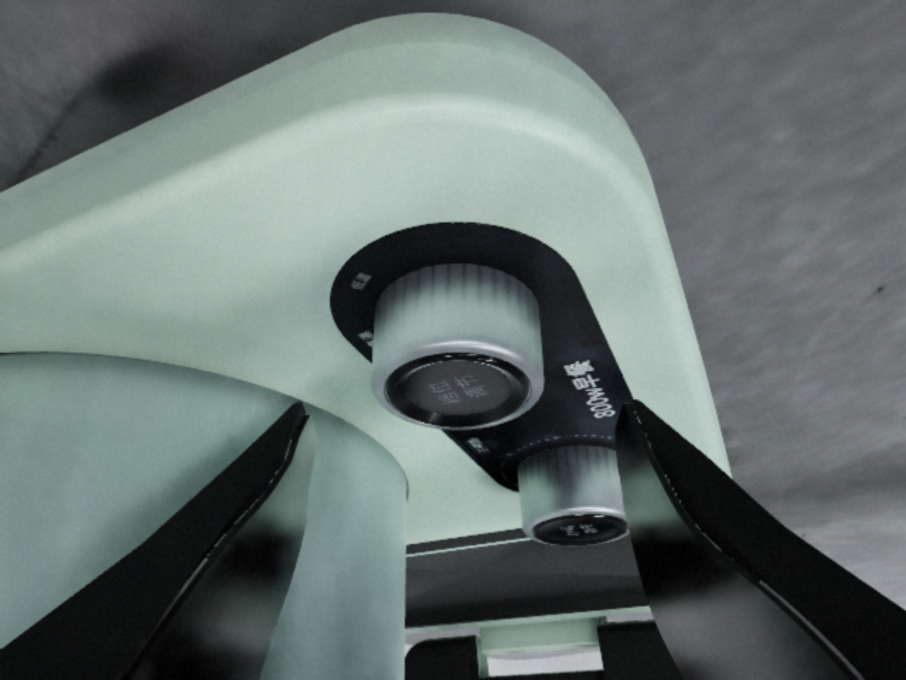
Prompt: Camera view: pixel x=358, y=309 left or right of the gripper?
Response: left

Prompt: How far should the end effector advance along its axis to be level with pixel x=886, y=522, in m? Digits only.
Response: 0.14

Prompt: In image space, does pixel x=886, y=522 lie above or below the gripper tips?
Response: below

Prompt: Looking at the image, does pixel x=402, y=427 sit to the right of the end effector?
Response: nope

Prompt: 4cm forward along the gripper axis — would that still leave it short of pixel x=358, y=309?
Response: nope

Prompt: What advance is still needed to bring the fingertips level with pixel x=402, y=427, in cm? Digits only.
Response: 3

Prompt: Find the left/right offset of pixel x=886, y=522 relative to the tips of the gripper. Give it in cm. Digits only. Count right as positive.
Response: 28

